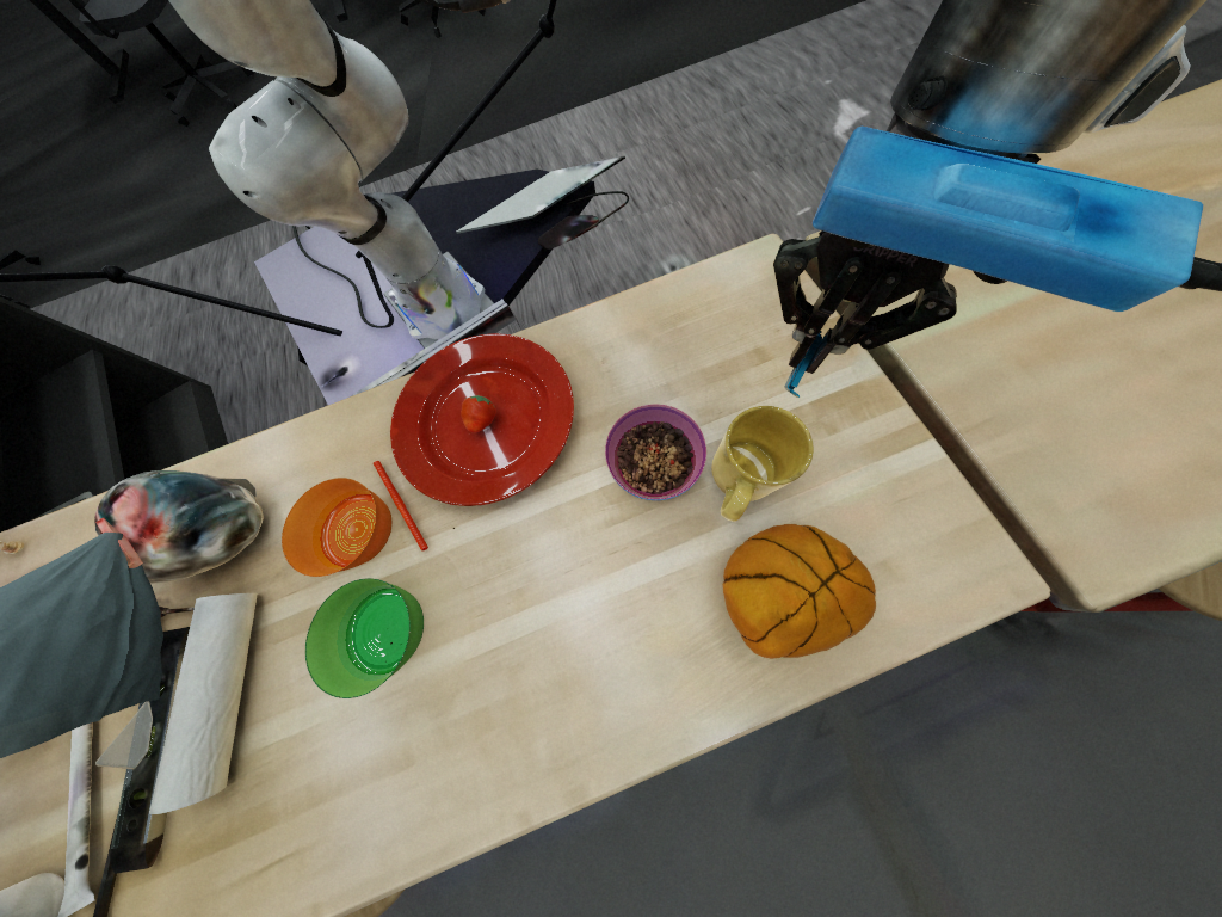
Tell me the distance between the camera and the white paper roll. 15.4 inches, roughly.
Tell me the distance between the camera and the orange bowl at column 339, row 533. 18.9 inches, roughly.
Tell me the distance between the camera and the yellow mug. 18.3 inches, roughly.
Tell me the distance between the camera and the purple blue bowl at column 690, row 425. 17.4 inches, roughly.
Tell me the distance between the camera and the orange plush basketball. 12.2 inches, roughly.
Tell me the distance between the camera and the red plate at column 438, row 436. 20.2 inches, roughly.
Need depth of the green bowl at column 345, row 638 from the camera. It's 17.1 inches away.
